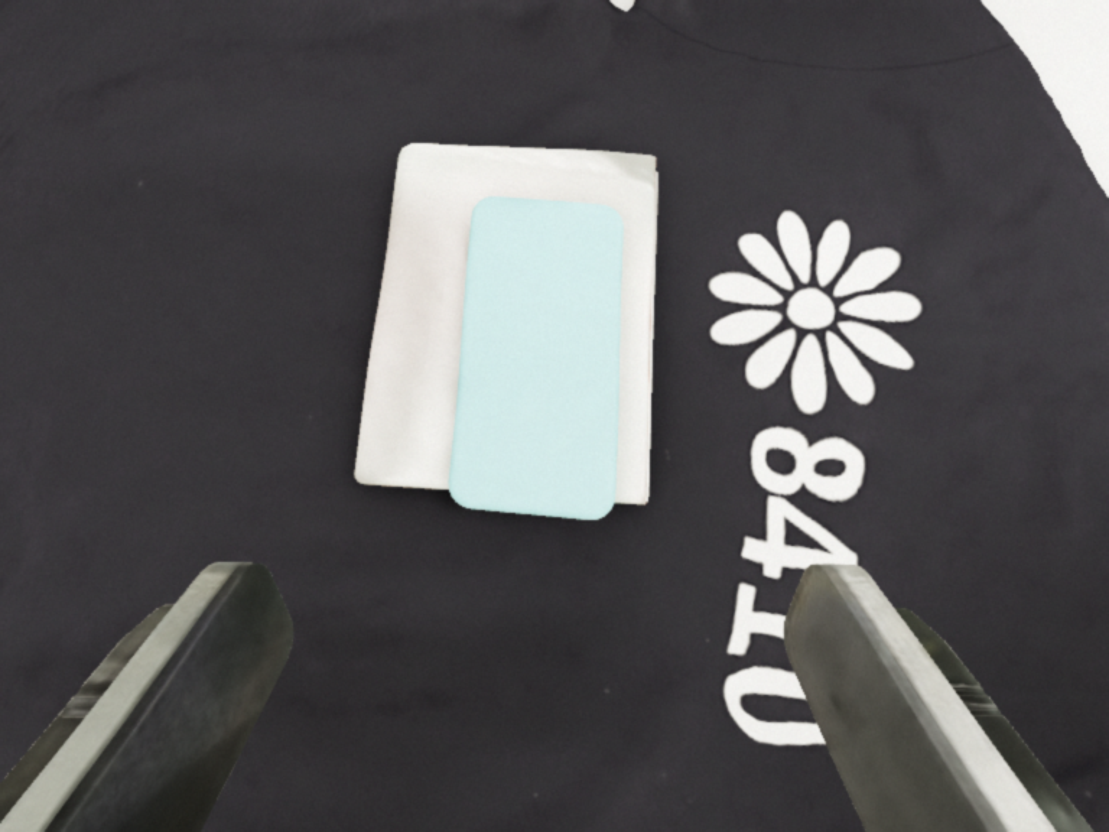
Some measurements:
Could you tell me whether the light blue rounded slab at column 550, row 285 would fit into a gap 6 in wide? Yes.
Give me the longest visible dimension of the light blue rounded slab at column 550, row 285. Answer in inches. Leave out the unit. 5.5
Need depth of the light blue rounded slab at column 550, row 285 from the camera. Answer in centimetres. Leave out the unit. 20.7
